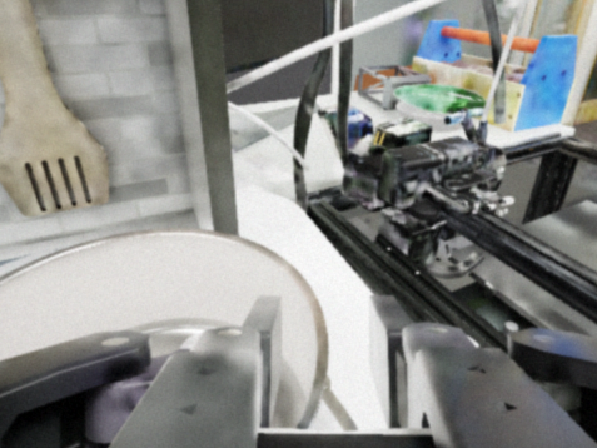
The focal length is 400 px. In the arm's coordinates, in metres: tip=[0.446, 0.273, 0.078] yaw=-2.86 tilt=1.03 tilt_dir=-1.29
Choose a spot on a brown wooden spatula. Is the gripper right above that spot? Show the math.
Brown wooden spatula: at (31, 93)
Where the gripper would land: (321, 440)
Offset right in the image ≈ -0.151 m
Offset up in the image ≈ 0.121 m
Image right, in the arm's axes = (cos(yaw), sin(yaw)) = (cos(-2.86), sin(-2.86)) = (-0.961, -0.278)
Image up, in the arm's axes = (-sin(yaw), cos(yaw)) = (0.278, -0.961)
Move = offset right · image right + offset up · image up = -0.151 · (-0.961, -0.278) + 0.121 · (0.278, -0.961) = (0.179, -0.074) m
Target = tip + move = (0.446, 0.273) + (0.179, -0.074) = (0.625, 0.199) m
Length of the move = √(0.179² + (-0.074)²) = 0.194 m
Lined up (within 0.02 m)? 0.194 ≥ 0.02, so no
